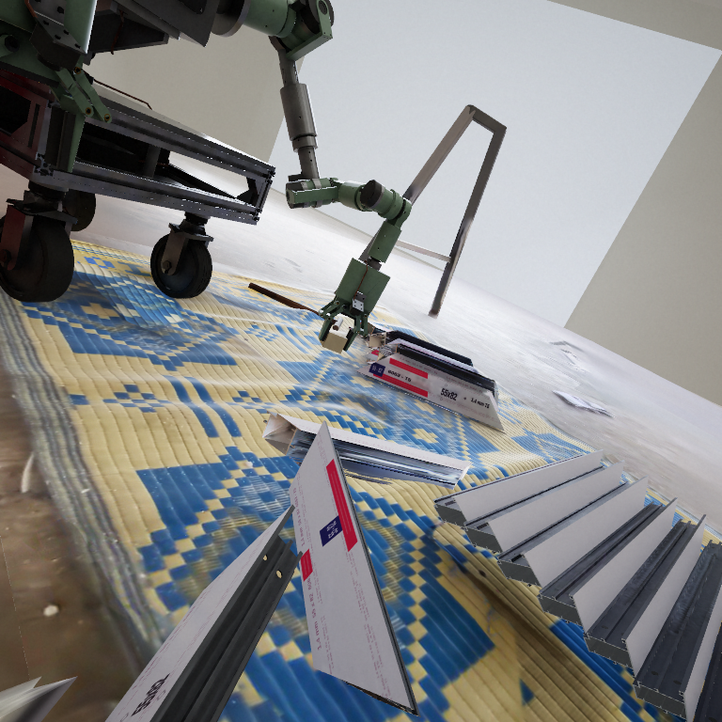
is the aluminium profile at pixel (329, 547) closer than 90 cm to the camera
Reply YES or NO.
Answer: YES
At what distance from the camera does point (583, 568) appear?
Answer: 71.8 cm
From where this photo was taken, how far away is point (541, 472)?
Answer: 92.1 cm
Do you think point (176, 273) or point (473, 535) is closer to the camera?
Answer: point (473, 535)
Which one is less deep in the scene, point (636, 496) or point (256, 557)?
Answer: point (256, 557)
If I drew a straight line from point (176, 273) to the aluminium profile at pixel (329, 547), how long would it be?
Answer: 79.2 cm
